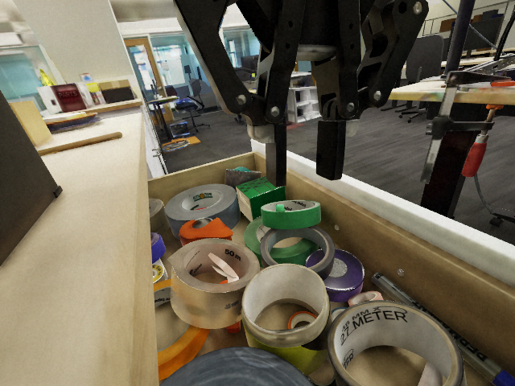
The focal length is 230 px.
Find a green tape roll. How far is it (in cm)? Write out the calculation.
Location: (279, 214)
Edges: (261, 214), (321, 214)
Size in pixels = 321 - 261 = 60 px
Real size ≈ 8.6 cm
Distance = focal length * real size / size in pixels = 230 * 8.6 / 60 = 33.0 cm
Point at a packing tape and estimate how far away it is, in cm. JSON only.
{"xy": [187, 289], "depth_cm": 22.4}
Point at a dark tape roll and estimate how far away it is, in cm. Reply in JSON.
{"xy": [317, 238], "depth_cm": 31.4}
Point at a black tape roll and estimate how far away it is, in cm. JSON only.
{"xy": [389, 325], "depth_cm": 20.7}
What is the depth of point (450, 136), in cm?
58.2
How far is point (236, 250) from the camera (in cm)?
29.9
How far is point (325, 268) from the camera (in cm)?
26.0
